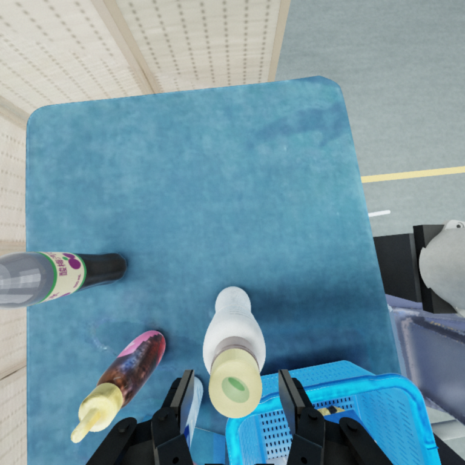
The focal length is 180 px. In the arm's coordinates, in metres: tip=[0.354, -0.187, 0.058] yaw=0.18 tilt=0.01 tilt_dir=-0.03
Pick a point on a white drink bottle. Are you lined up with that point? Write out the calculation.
White drink bottle: pixel (232, 306)
Where the gripper would land: (236, 376)
Offset right in the image ≈ -0.003 m
Offset up in the image ≈ 0.034 m
Image right, in the arm's axes = (cos(yaw), sin(yaw)) = (cos(0.18), sin(0.18)) = (0.984, 0.179)
Image up, in the arm's axes = (-sin(yaw), cos(yaw)) = (-0.179, 0.984)
Move = offset right · image right + offset up · image up = -0.003 · (0.984, 0.179) + 0.034 · (-0.179, 0.984) = (-0.009, 0.033) m
New position = tip + move = (0.354, -0.187) + (-0.009, 0.033) = (0.345, -0.154) m
Distance to move = √((-0.009)² + 0.033²) = 0.034 m
Lined up (within 0.02 m)? 0.034 ≥ 0.02, so no
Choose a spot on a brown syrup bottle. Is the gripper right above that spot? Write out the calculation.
Brown syrup bottle: pixel (126, 373)
Where the gripper would land: (236, 376)
Offset right in the image ≈ -0.141 m
Offset up in the image ≈ -0.056 m
Image right, in the arm's axes = (cos(yaw), sin(yaw)) = (cos(0.18), sin(0.18)) = (0.984, 0.179)
Image up, in the arm's axes = (-sin(yaw), cos(yaw)) = (-0.179, 0.984)
Move = offset right · image right + offset up · image up = -0.141 · (0.984, 0.179) + (-0.056) · (-0.179, 0.984) = (-0.129, -0.080) m
New position = tip + move = (0.354, -0.187) + (-0.129, -0.080) = (0.225, -0.267) m
Distance to move = √((-0.129)² + (-0.080)²) = 0.152 m
Lined up (within 0.02 m)? 0.152 ≥ 0.02, so no
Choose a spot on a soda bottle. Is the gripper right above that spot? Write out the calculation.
Soda bottle: pixel (42, 277)
Where the gripper would land: (236, 376)
Offset right in the image ≈ -0.211 m
Offset up in the image ≈ 0.076 m
Image right, in the arm's axes = (cos(yaw), sin(yaw)) = (cos(0.18), sin(0.18)) = (0.984, 0.179)
Image up, in the arm's axes = (-sin(yaw), cos(yaw)) = (-0.179, 0.984)
Move = offset right · image right + offset up · image up = -0.211 · (0.984, 0.179) + 0.076 · (-0.179, 0.984) = (-0.221, 0.037) m
New position = tip + move = (0.354, -0.187) + (-0.221, 0.037) = (0.133, -0.150) m
Distance to move = √((-0.221)² + 0.037²) = 0.224 m
Lined up (within 0.02 m)? 0.224 ≥ 0.02, so no
